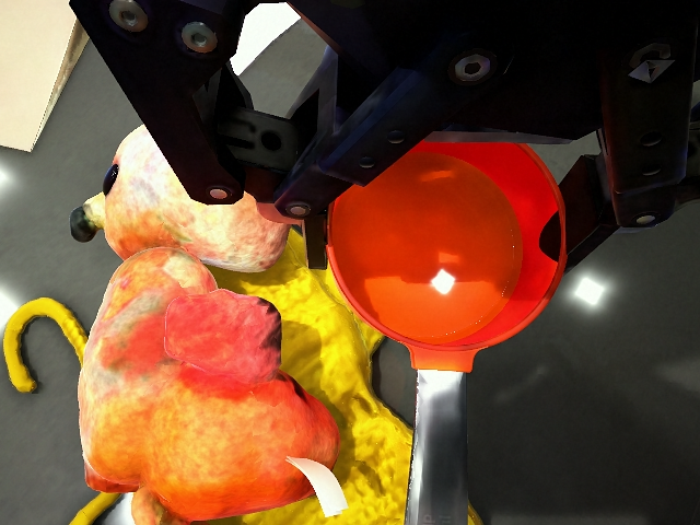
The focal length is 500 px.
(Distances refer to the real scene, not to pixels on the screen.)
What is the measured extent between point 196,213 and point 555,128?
0.14 metres

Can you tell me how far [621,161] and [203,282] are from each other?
15.5 cm

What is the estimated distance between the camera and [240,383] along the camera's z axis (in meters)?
0.18

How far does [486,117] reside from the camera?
0.09m

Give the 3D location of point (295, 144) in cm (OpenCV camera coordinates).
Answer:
(-1.3, -2.8, 11.9)

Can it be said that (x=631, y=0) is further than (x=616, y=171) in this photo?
No

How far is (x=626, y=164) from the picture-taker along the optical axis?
0.09 meters

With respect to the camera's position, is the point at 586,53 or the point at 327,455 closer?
the point at 586,53

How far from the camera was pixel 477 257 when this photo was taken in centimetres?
17.8

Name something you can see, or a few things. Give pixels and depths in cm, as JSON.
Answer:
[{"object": "yellow string", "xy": [22, 382], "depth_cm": 25.3}]

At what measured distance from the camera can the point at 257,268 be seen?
222 mm

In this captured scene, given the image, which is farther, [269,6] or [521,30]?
[269,6]

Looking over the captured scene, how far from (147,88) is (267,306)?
0.11 m

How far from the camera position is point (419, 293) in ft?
0.57

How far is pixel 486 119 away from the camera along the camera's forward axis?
0.09 metres

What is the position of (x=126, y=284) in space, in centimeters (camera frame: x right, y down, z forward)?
(-8.6, 0.9, 18.6)

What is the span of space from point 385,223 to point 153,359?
3.80 inches

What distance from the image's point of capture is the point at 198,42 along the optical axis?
73mm
